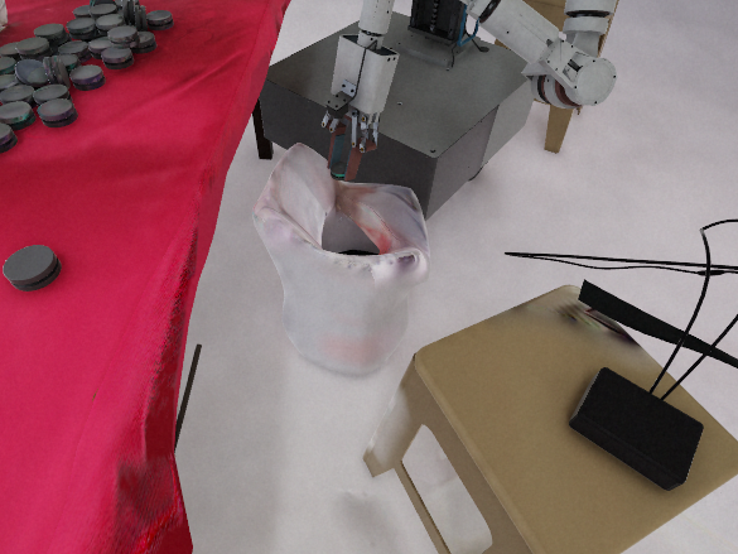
**Which of the tan plastic stool seen at <568, 415> and the dark grey disc seen at <41, 271> is at the greater distance from the camera?**
the tan plastic stool

**Estimate how far from the lens the white bag seen at <339, 268> is. [metres]**
about 0.738 m

**how far away is the spot at pixel <411, 486> from the camera in this shot
[metres]**
about 0.760 m

**Which is more close to camera, the spot at pixel <332, 52> or the spot at pixel <516, 18>?**
the spot at pixel <516, 18>

**Camera-to-spot at pixel <457, 94> range (metres)?**
about 1.145 m

**how far away is the spot at pixel <274, 80> from the camera in this shot
[metres]**
about 1.152 m

**What's the camera depth reading for the spot at pixel <525, 370> (metres)?**
about 0.603 m

**Would you say the spot at pixel <626, 514> lies more than 0.4 m from where the camera is?**
yep

